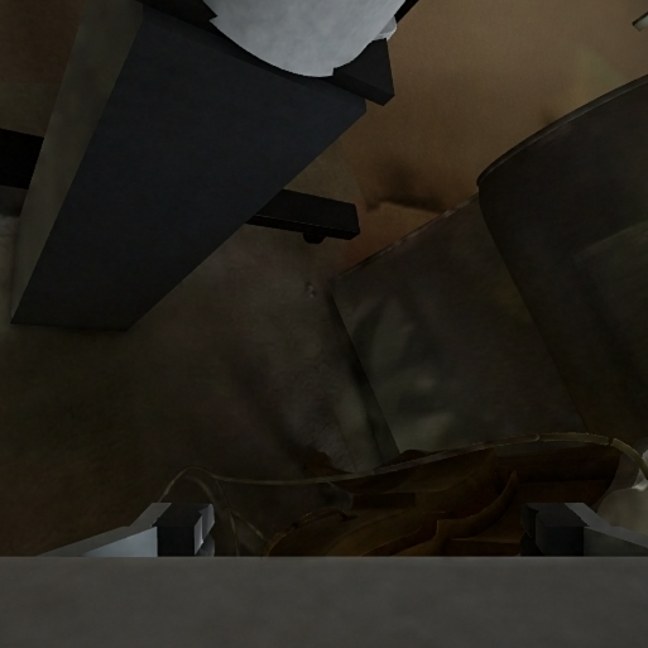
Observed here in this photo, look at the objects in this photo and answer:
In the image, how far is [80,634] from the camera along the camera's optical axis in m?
0.066

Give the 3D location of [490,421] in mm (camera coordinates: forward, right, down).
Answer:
(805, 254, 148)

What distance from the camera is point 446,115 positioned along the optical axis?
1.399 meters

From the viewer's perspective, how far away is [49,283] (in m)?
0.575

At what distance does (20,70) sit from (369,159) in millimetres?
662

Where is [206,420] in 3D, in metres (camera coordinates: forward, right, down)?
(0.805, -0.174, 0.143)

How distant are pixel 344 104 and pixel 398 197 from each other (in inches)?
35.02

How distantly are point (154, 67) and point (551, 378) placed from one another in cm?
61.3

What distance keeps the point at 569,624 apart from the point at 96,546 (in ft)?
0.285

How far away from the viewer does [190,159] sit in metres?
0.378

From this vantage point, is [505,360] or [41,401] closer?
[41,401]

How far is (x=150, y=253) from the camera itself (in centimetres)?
52.2

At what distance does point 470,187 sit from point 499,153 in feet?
0.729

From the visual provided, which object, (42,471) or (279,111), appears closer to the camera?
(279,111)

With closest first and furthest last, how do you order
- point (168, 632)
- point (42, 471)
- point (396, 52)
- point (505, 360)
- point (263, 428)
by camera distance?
point (168, 632) < point (42, 471) < point (505, 360) < point (263, 428) < point (396, 52)

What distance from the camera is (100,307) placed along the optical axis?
66.1cm

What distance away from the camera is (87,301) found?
25.06 inches

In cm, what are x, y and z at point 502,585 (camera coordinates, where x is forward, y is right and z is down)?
(7.5, 2.5, 3.7)

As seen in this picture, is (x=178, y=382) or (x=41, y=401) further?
(x=178, y=382)

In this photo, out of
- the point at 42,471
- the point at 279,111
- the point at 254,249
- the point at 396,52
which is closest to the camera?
the point at 279,111

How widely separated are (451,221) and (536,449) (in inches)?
13.73

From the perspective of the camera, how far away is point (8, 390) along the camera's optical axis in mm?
673

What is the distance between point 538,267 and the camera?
52.8cm
